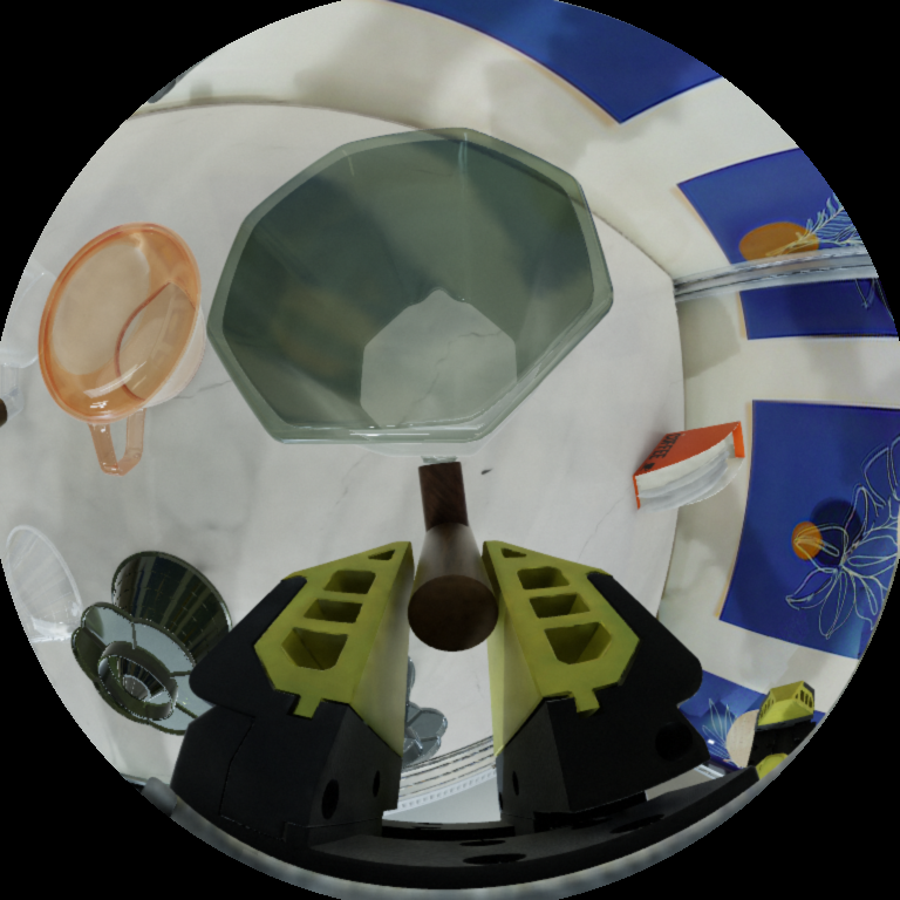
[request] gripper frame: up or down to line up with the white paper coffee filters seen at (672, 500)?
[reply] down
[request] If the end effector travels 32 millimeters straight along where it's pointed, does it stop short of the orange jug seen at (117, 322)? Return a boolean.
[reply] false
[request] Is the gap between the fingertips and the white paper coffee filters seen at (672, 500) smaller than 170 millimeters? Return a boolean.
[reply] false
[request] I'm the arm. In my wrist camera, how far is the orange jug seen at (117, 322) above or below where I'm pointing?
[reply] up: 85 millimeters
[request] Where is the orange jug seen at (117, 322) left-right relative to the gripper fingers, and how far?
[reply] left: 138 millimeters
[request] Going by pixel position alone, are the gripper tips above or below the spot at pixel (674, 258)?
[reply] below
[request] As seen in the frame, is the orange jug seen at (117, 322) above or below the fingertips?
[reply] above
